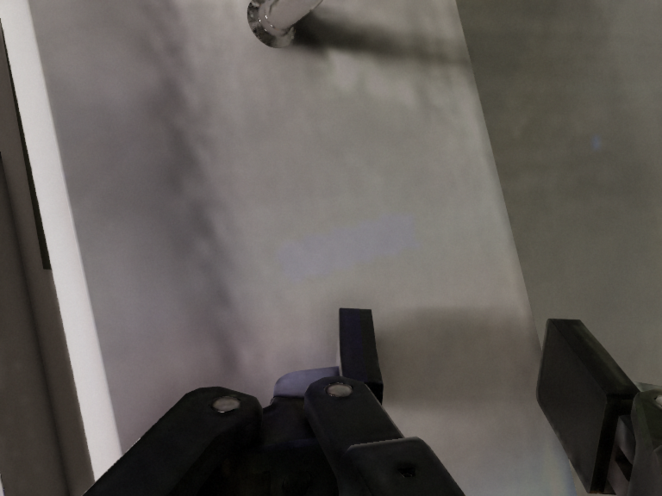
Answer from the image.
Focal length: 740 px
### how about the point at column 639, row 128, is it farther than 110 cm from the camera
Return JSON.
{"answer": false}

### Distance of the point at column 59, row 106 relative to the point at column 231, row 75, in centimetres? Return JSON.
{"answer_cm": 4.1}

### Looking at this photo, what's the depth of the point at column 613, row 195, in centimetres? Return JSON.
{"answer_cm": 47.6}

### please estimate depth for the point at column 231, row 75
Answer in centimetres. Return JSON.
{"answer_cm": 17.1}

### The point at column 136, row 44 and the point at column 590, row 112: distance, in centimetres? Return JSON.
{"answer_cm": 38.5}

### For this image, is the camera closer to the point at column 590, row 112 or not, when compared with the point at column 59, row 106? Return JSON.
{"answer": false}

